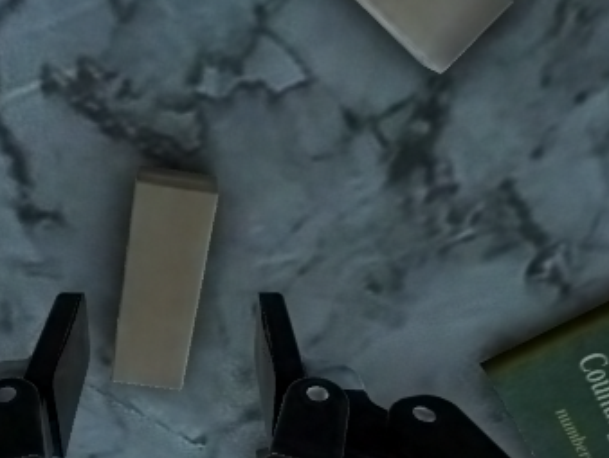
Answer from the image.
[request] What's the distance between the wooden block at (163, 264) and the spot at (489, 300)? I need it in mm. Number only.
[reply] 117
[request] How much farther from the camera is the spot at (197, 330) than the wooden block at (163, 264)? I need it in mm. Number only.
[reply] 31
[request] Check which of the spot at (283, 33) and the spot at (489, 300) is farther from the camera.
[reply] spot at (489, 300)
